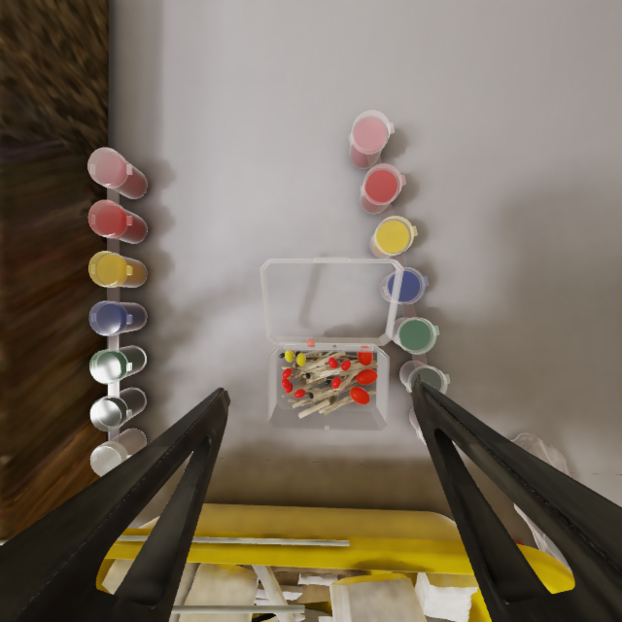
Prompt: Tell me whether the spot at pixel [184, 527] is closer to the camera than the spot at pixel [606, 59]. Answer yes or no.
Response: yes

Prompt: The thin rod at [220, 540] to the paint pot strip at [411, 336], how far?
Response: 14.9 cm

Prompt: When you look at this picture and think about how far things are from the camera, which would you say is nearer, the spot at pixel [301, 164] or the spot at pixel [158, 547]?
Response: the spot at pixel [158, 547]

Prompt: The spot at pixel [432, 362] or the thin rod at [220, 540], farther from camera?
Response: the spot at pixel [432, 362]

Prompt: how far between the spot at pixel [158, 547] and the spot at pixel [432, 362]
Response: 16.4 cm

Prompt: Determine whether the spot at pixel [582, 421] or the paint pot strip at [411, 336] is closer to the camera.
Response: the paint pot strip at [411, 336]

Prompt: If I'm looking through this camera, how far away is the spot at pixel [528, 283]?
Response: 13.5 cm

